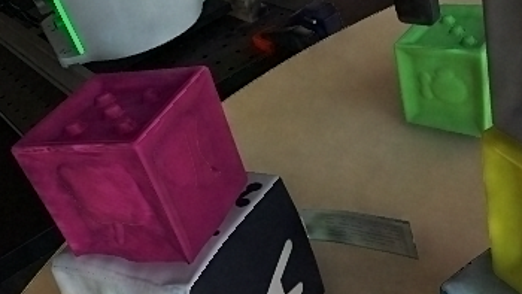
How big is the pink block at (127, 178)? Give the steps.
Real size ≈ 7.5 cm
Edges: (55, 223), (226, 118)
Size in the image = √((226 - 55)² + (223 - 118)²) = 201 px
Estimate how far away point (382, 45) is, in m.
0.50
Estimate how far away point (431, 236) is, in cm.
33.8
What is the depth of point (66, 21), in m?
0.67
